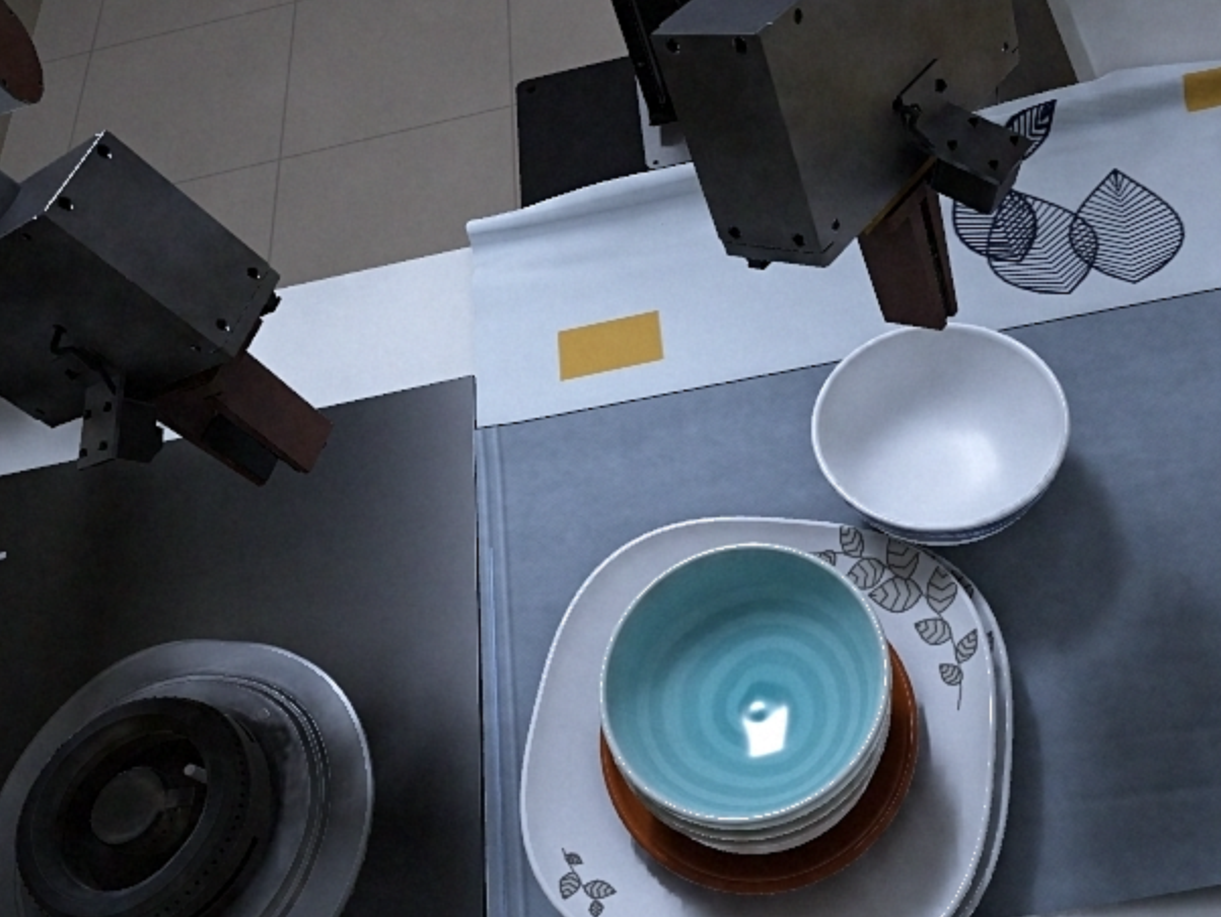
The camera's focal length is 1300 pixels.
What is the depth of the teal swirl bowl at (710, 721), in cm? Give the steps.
Physical size ≈ 11.9 cm
Opposite edges: (640, 791), (851, 580)
Size in pixels = √((851 - 640)² + (791 - 580)²) = 298 px
Depth = focal length × physical size / size in pixels = 1300 × 11.9 / 298 = 51.9 cm
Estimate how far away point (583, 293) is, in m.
0.77
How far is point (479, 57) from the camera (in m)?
2.19
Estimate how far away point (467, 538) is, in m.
0.69
